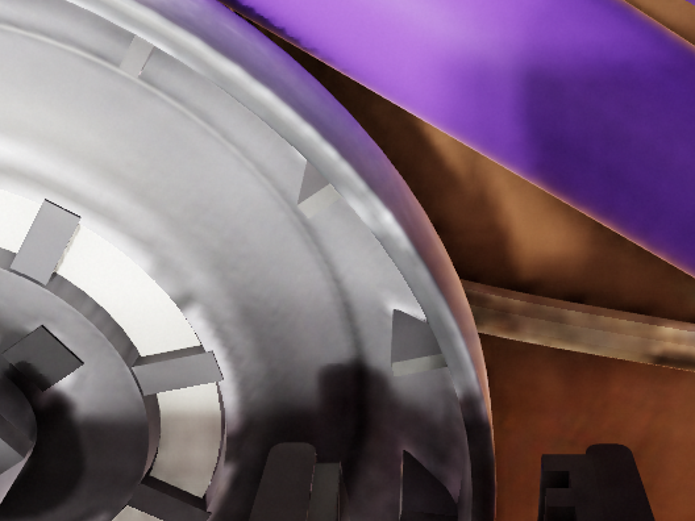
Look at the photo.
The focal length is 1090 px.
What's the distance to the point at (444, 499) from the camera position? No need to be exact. 0.10 m
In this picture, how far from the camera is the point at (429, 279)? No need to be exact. 0.08 m
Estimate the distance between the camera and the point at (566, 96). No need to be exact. 0.08 m
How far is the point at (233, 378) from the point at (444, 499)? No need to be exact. 0.02 m
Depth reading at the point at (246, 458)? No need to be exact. 0.11 m
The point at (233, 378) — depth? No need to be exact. 0.10 m
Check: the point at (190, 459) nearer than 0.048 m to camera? No
